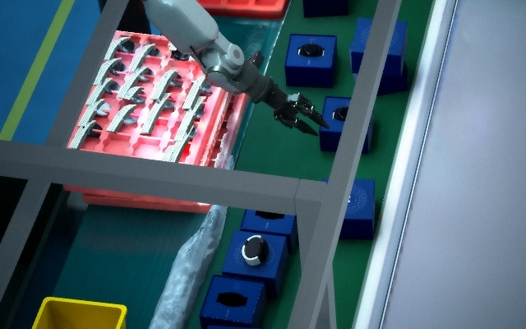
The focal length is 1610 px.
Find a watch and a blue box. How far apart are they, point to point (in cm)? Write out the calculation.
Watch: at (106, 68), depth ≈ 409.1 cm
Blue box: at (304, 70), depth ≈ 412.6 cm
Offset across the image ≈ 50.3 cm
Depth offset = 412.6 − 409.1 = 3.5 cm
Straight-line distance = √(offset across the image² + depth offset²) = √(50.3² + 3.5²) = 50.4 cm
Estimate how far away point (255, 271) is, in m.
3.683
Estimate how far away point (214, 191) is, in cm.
236.7
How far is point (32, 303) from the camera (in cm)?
442.2
